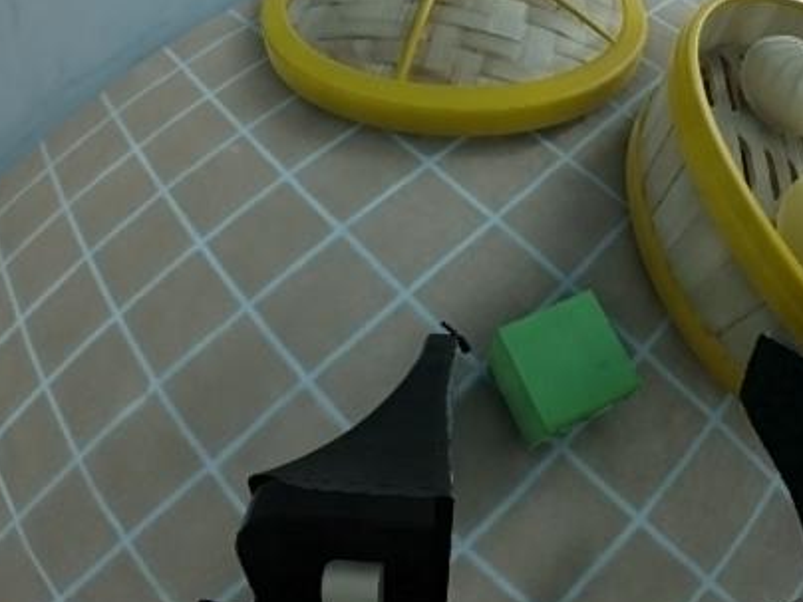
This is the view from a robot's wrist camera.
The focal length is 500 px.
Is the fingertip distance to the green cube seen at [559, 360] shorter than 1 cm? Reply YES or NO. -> NO
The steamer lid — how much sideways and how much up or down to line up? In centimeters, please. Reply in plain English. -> The gripper is lined up with the steamer lid once it moves 3.7 cm to the left and 10.0 cm up.
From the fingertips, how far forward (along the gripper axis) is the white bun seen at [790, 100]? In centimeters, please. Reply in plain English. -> For the fingertips to be even with the white bun seen at [790, 100], the arm must advance 9.0 cm.
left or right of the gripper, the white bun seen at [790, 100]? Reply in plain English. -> Relative to the end effector, the white bun seen at [790, 100] falls on the right.
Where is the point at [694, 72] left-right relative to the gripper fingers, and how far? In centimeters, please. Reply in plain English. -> The horizontal offset in the image from the tool tip to the point at [694, 72] is 4.4 cm to the right.
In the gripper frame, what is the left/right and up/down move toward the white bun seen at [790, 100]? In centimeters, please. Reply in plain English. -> To line the gripper up with the white bun seen at [790, 100] in its own frame, it should move 10.6 cm to the right and 7.1 cm up.
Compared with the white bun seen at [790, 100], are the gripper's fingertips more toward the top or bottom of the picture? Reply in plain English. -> The gripper's fingertips are closer to the bottom edge than the white bun seen at [790, 100].
